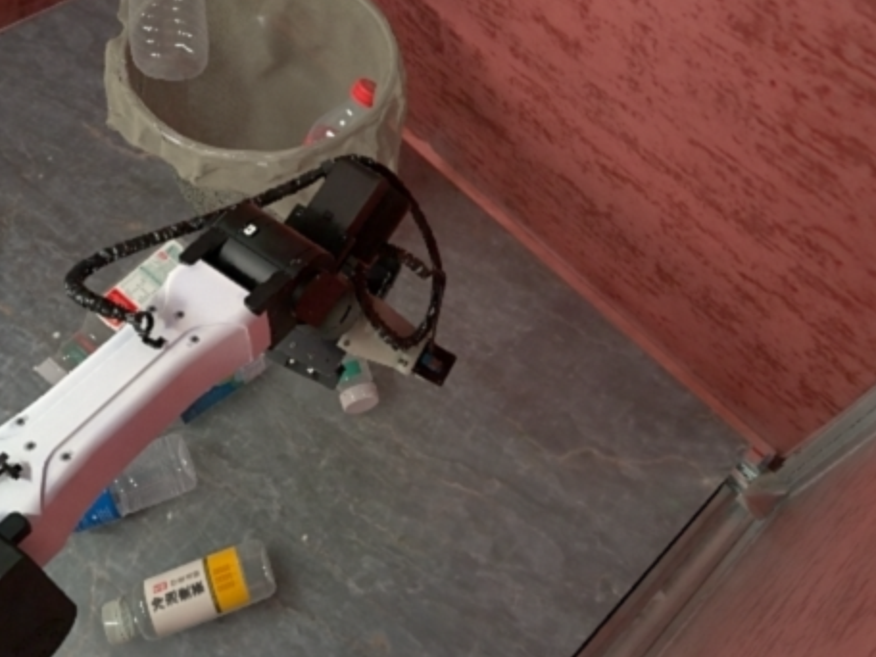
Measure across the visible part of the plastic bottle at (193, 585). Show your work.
Real size ~ 5.3 cm
Edges: (186, 565), (207, 620)
Apparent size = sqrt((207 - 186)**2 + (620 - 565)**2) = 59 px
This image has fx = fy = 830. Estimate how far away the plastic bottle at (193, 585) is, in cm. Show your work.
Depth = focal length * real size / apparent size = 830 * 5.3 / 59 = 74.6 cm
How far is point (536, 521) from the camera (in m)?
0.89
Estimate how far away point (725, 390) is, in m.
0.99
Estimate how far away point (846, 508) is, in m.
0.66
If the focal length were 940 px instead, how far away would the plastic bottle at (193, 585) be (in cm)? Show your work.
Depth = focal length * real size / apparent size = 940 * 5.3 / 59 = 84.4 cm
